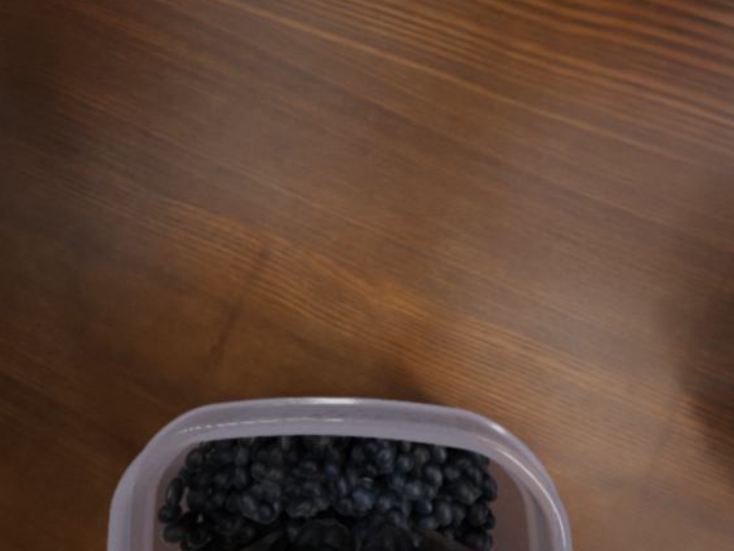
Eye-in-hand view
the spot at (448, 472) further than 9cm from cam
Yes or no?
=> yes
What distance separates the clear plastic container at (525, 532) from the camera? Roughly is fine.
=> The depth is 12cm.
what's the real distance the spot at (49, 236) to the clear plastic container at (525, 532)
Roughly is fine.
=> approx 29cm
